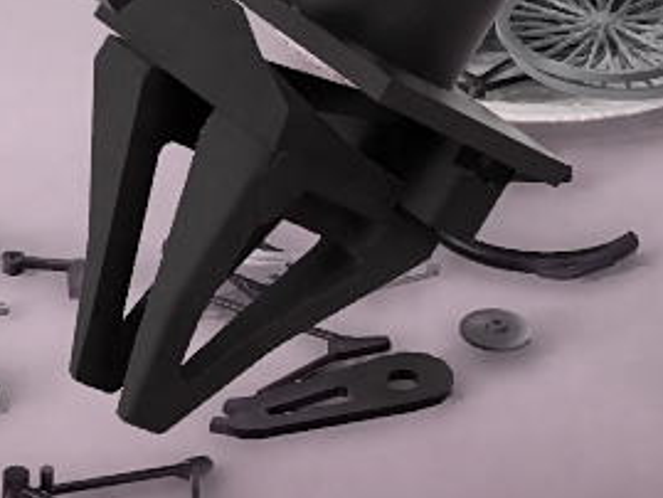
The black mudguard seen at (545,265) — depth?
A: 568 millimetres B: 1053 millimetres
B
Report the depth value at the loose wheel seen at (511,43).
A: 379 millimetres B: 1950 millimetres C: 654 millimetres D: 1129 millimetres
D
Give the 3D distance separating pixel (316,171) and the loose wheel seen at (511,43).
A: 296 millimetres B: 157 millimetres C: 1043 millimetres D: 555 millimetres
A
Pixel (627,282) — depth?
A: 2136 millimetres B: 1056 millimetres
B
